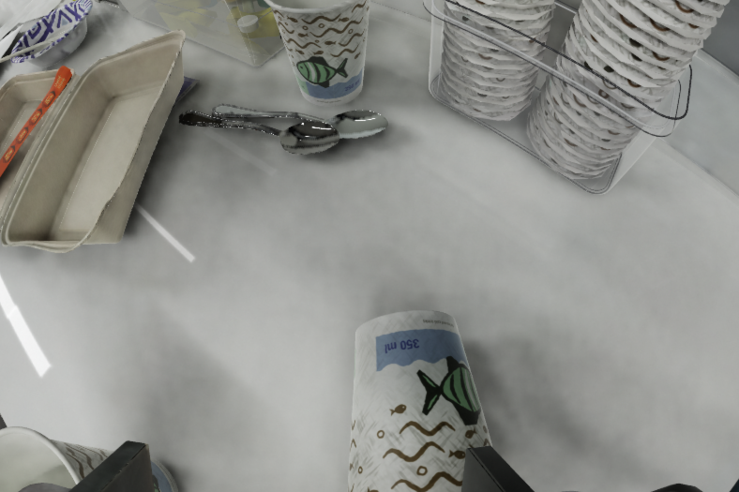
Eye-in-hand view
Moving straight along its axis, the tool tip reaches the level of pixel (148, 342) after 0.17 m.
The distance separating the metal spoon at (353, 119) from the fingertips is 0.29 m.
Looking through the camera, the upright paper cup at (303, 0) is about 0.32 m away.
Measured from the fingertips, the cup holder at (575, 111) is 0.27 m away.
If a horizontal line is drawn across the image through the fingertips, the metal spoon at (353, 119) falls above it.
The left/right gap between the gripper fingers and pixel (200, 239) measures 0.09 m to the left.
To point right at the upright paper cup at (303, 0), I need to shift 0.01 m to the left and 0.28 m up.
